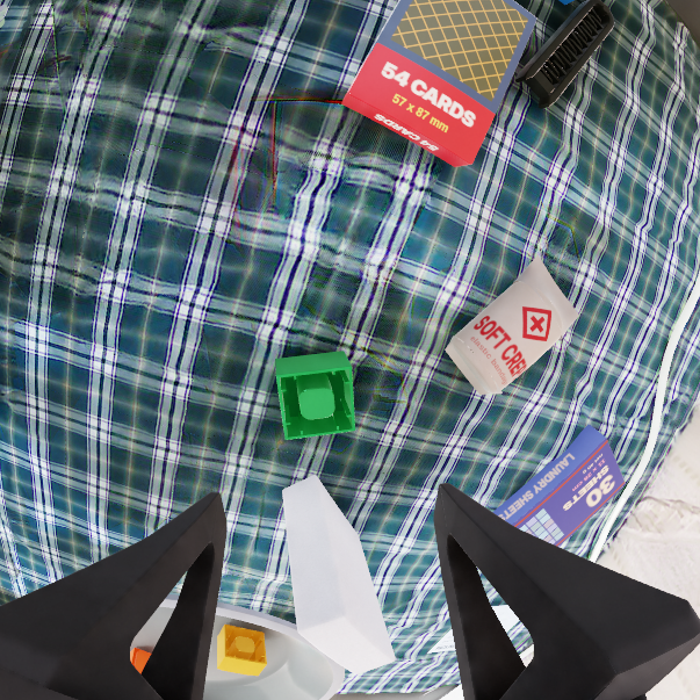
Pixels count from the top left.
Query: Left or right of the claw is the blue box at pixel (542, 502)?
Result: right
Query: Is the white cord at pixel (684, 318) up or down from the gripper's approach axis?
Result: up
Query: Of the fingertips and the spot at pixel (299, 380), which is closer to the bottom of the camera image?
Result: The fingertips
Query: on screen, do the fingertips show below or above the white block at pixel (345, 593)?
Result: Above
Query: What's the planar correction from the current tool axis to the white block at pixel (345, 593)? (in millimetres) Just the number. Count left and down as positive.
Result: -7, 61
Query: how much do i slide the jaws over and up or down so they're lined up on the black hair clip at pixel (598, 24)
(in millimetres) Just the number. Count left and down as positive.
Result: -148, -197
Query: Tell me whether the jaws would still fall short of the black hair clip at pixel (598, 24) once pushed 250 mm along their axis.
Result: Nope
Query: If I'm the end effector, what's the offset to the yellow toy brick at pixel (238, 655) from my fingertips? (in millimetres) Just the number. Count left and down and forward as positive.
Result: 64, 204, 50
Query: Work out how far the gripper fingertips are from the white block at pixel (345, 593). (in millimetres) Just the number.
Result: 62
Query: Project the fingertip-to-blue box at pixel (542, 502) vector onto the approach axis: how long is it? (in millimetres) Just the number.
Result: 87
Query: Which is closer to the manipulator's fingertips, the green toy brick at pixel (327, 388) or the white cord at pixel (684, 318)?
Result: green toy brick
